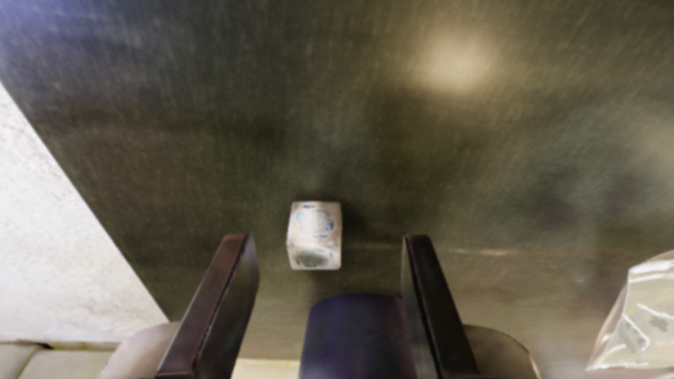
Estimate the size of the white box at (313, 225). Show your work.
Actual span ~ 2.1 cm
Opposite edges: (313, 202), (313, 269)
Span in the image = 269 - 202 = 67 px
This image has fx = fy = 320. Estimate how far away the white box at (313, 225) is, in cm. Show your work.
Depth = focal length * actual span / span in the image = 320 * 2.1 / 67 = 10.0 cm
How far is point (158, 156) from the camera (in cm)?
9.4
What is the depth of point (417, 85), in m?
0.079
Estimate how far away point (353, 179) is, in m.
0.101
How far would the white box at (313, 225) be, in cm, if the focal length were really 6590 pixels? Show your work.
Depth = focal length * actual span / span in the image = 6590 * 2.1 / 67 = 206.6 cm
